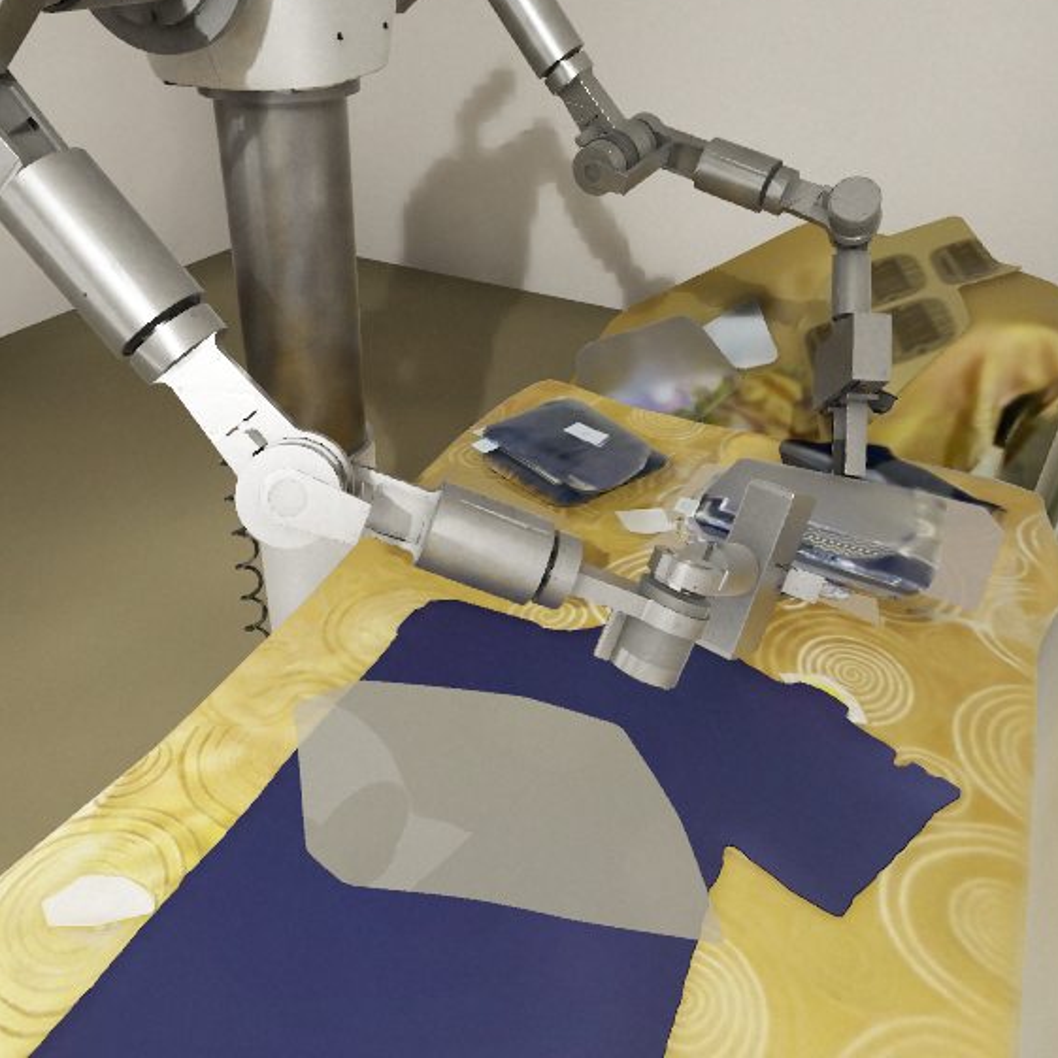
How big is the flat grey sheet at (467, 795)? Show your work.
Physical size ~ 31.9 cm
Opposite edges: (300, 769), (684, 830)
Apparent size = sqrt((684 - 300)**2 + (830 - 769)**2) = 389 px
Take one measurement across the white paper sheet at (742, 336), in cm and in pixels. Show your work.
Physical size ~ 13.7 cm
Opposite edges: (717, 346), (767, 327)
Apparent size = sqrt((767 - 717)**2 + (346 - 327)**2) = 53 px
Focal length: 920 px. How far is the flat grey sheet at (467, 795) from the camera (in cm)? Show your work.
Depth = focal length * physical size / apparent size = 920 * 31.9 / 389 = 75.4 cm
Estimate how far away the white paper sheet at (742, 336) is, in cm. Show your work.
Depth = focal length * physical size / apparent size = 920 * 13.7 / 53 = 237.8 cm
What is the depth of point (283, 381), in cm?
105.1
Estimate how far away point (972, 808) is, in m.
0.782
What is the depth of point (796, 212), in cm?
117.5
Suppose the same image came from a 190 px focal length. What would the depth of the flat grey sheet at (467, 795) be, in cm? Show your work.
Depth = focal length * physical size / apparent size = 190 * 31.9 / 389 = 15.6 cm
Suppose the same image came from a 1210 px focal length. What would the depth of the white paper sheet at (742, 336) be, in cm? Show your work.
Depth = focal length * physical size / apparent size = 1210 * 13.7 / 53 = 312.8 cm
